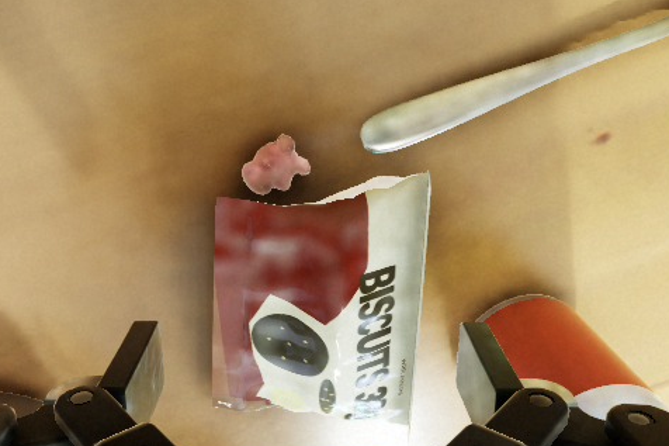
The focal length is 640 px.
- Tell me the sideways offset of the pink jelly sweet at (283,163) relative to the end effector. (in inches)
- Left 0.3 in.
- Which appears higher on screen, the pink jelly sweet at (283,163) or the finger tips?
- The pink jelly sweet at (283,163).
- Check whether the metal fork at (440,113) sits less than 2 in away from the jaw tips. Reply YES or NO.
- NO.
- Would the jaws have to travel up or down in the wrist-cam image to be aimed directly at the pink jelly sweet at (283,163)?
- Up.
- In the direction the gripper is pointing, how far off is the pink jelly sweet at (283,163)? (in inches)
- 0.8 in.
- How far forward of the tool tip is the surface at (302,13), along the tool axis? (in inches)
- 0.9 in.
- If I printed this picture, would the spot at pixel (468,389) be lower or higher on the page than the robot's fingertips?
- Lower.
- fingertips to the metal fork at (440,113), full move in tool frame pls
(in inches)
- Right 1.7 in; up 2.5 in; forward 1.2 in.
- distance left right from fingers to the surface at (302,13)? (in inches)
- Left 0.1 in.
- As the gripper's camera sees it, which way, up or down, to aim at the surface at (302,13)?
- Up.
